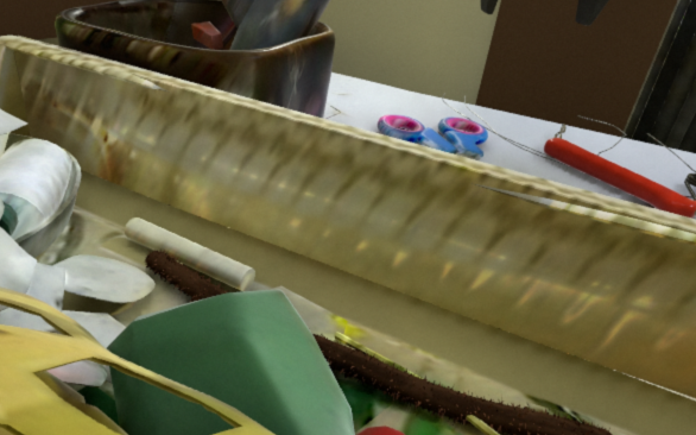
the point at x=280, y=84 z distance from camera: 22.8cm.
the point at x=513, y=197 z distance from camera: 14.9cm.
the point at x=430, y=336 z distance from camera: 16.7cm.
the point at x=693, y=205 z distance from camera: 27.1cm.
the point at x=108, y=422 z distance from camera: 8.6cm.
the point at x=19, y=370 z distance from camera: 6.2cm.
